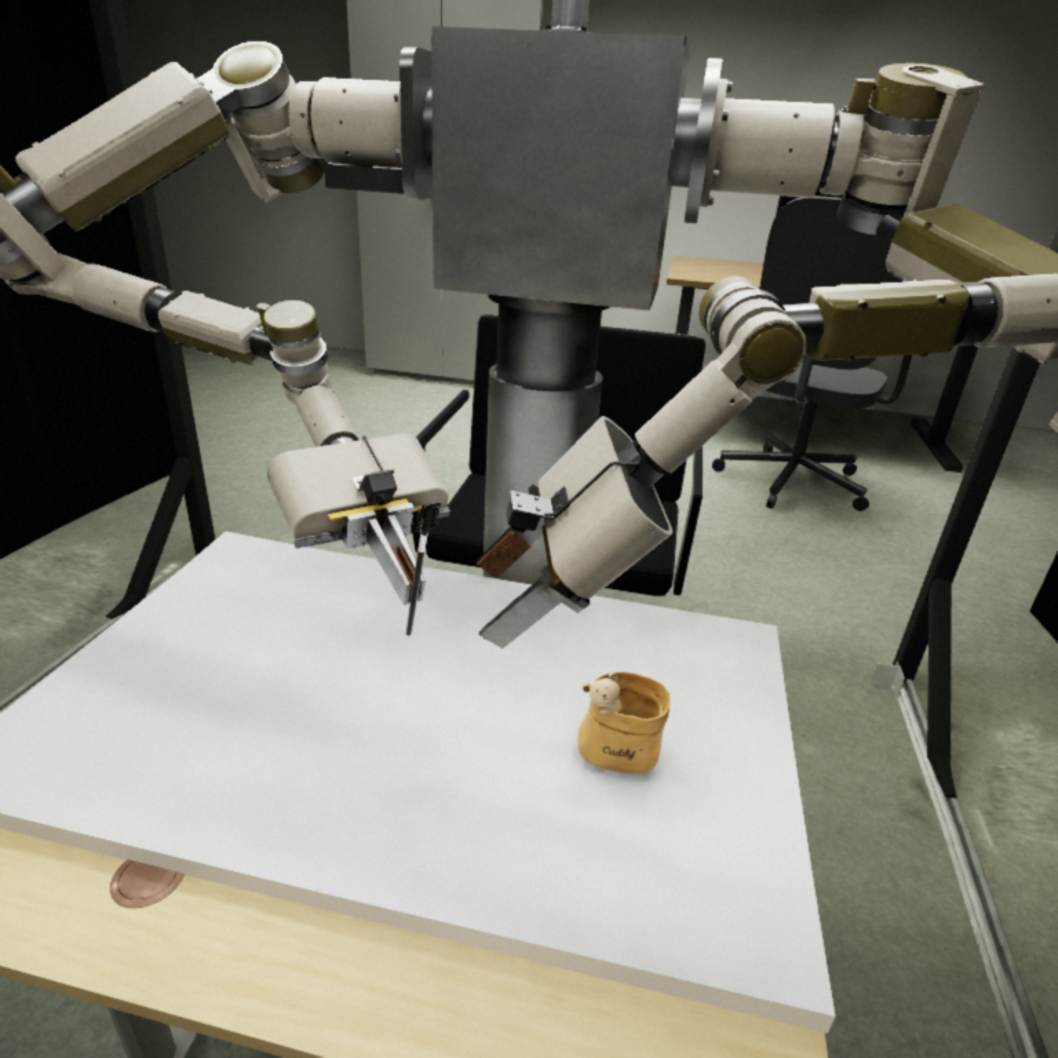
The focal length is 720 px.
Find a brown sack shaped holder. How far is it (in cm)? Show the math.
Position in the image: (634, 748)
Opposite edges: (611, 769), (630, 672)
Apparent size = sqrt((630 - 611)^2 + (769 - 672)^2) = 99 px
Real size ≈ 9.6 cm
Depth = focal length * real size / apparent size = 720 * 9.6 / 99 = 69.8 cm
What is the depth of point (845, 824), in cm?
152.2
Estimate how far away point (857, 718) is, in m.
1.811
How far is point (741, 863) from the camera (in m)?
0.632
